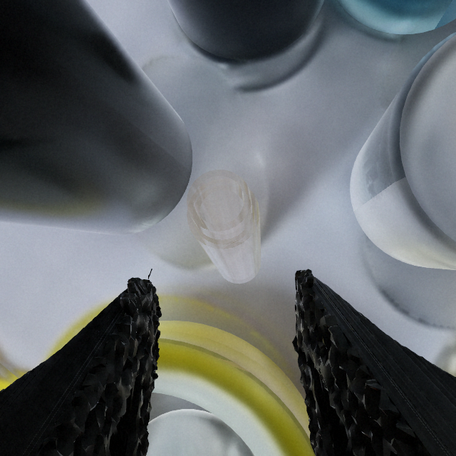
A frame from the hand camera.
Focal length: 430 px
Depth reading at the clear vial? 10.0 centimeters
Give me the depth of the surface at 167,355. 13.3 centimeters
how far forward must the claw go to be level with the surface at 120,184 2.8 centimeters
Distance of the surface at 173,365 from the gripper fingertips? 4.4 centimeters
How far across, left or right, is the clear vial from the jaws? right by 0.3 centimeters
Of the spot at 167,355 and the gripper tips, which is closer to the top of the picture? the gripper tips
